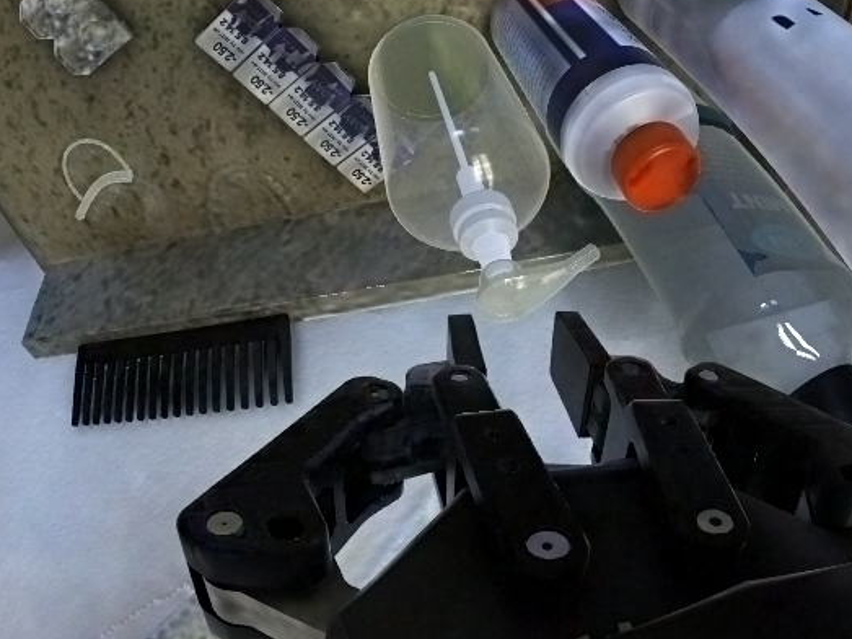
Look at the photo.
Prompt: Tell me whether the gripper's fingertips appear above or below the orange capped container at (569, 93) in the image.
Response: below

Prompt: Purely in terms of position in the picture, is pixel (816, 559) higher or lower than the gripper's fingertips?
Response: lower

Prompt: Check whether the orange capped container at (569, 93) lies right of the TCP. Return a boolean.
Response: true

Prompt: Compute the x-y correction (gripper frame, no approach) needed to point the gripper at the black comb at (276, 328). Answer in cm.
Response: left: 10.9 cm; down: 6.5 cm

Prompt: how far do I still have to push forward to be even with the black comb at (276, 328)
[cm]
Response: 15.9 cm

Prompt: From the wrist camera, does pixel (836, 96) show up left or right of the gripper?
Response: right

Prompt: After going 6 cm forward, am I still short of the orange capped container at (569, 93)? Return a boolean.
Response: true

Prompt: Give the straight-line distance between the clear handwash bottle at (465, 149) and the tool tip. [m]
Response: 0.084 m

